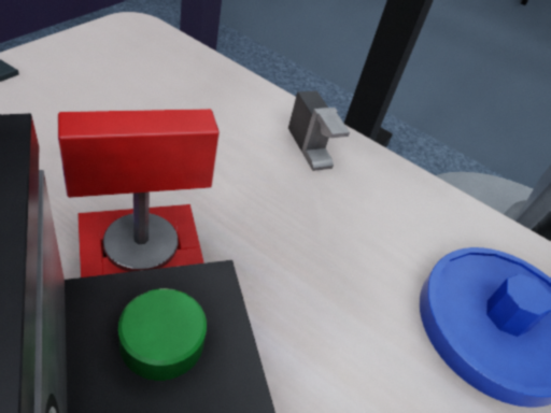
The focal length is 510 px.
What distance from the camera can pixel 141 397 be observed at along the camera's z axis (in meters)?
0.136

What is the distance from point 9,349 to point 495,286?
0.655ft

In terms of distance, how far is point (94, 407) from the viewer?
0.132 meters

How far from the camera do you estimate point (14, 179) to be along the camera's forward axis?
0.320 feet

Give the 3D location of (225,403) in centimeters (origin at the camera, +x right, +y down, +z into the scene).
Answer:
(-1.4, 5.4, 13.9)

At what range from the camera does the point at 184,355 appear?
0.446 feet

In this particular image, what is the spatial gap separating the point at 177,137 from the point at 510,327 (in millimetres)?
151

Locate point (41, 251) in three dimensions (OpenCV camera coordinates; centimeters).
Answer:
(-4.9, 0.9, 10.7)

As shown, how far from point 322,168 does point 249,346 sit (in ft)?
0.436

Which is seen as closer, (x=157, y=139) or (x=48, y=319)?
(x=48, y=319)

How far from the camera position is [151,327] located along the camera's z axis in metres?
0.139

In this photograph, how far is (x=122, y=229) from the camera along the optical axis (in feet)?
0.604

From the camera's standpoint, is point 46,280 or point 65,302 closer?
point 46,280

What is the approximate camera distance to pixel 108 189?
15.3 cm

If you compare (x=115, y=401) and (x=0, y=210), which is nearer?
(x=0, y=210)

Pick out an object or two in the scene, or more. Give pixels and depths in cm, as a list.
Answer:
- blue lid [500, 328]: 20.5 cm
- clip [313, 128]: 25.8 cm
- red switch [118, 155]: 14.5 cm

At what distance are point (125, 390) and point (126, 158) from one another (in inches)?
2.51

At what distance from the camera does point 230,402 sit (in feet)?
0.458
